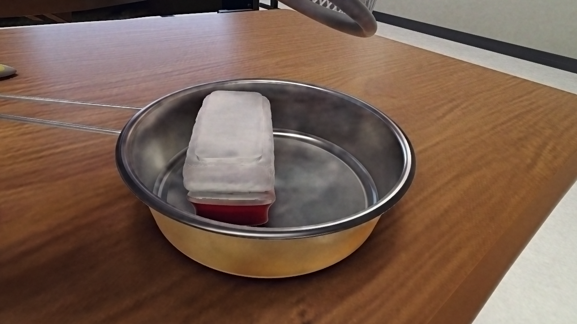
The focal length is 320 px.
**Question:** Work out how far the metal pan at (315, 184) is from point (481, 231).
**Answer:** About 6.7 centimetres

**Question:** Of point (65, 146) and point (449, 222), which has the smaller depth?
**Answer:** Point (449, 222)

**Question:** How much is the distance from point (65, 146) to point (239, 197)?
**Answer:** About 10.7 centimetres

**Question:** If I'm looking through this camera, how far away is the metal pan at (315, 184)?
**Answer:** About 13.7 centimetres

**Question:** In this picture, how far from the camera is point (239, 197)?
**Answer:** About 9.7 centimetres

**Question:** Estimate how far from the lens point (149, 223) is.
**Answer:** About 11.4 centimetres

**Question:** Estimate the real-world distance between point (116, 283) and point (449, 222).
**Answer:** About 12.1 centimetres

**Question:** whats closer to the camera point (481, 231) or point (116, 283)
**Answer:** Point (116, 283)

